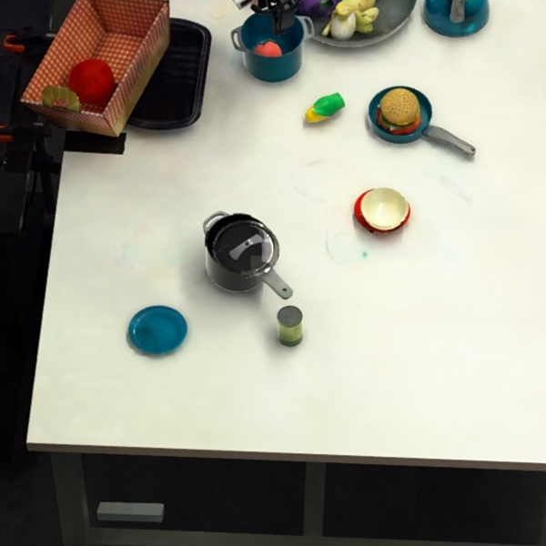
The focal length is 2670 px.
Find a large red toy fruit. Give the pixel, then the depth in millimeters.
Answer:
(95,86), 4695 millimeters

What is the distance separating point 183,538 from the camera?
483.7 centimetres

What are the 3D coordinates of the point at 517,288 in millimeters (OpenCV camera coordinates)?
(416, 26, 4545)

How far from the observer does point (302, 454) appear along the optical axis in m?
4.36

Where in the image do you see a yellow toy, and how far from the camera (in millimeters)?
(342, 20), 4813 millimeters

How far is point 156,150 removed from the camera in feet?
15.51

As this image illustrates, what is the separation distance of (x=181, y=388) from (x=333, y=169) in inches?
20.54

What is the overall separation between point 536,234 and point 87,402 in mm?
833

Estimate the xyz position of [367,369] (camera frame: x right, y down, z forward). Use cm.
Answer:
(15.7, 16.0, 445.5)

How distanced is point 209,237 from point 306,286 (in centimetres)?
18.6

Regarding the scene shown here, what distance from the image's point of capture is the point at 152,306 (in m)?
4.52

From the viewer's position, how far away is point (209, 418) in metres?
4.40

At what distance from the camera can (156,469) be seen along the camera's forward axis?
17.187ft

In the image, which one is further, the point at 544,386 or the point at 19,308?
the point at 19,308

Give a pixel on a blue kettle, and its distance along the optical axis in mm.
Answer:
(454, 11), 4806 mm

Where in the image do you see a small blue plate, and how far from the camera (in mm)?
[143, 327], 4506 mm

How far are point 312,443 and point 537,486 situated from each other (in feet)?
3.13

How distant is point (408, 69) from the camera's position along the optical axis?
4.82 metres

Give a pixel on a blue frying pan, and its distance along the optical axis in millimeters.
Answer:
(439, 135), 4708 millimeters

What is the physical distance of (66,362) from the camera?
447.1 centimetres

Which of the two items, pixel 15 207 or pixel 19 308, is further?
pixel 19 308

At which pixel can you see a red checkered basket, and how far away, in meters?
(145, 33), 4.799 meters
